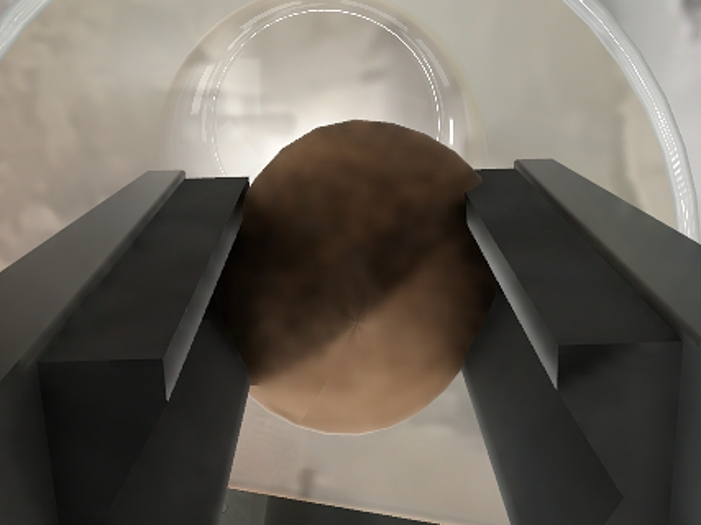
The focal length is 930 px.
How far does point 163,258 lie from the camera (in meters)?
0.076

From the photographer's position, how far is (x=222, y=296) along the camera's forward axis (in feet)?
0.331

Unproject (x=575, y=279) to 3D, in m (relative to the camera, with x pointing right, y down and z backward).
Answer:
(0.016, 0.001, -0.067)

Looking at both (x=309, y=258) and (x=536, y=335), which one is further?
(x=309, y=258)

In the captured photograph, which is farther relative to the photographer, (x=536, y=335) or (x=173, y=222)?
(x=173, y=222)

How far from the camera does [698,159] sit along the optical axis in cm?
23.1

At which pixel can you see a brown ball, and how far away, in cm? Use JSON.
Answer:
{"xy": [386, 266], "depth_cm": 9.1}

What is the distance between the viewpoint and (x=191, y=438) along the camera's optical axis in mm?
76

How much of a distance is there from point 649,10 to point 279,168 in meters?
0.154

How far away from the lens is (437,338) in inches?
3.75

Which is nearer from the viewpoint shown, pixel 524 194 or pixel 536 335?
pixel 536 335

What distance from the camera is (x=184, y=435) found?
0.248 feet

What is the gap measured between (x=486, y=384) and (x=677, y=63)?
0.161 meters

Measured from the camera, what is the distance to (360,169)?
94 millimetres

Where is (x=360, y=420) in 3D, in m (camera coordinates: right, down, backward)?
(0.001, 0.017, -0.101)

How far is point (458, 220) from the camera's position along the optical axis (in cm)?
9.5

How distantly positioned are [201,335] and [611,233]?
41 millimetres
